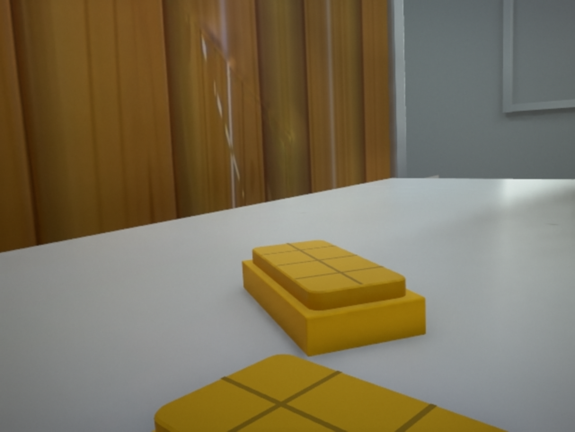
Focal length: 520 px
Question: As seen in the photo, which lies farther from the camera: pixel 23,178 or the yellow flat brick near 321,314?
Answer: pixel 23,178

Question: As seen in the photo, which lies farther from the camera: pixel 21,338 or pixel 211,95?
Answer: pixel 211,95

Question: As seen in the photo, which lies farther from the camera: pixel 74,130 or pixel 309,285?
Answer: pixel 74,130

Question: As seen in the photo, which lies farther from the camera: pixel 274,145 or pixel 132,144?
Answer: pixel 274,145

Question: distance from the yellow flat brick near 321,314 to pixel 274,145? Measure in cm. Number only.
Answer: 43.4

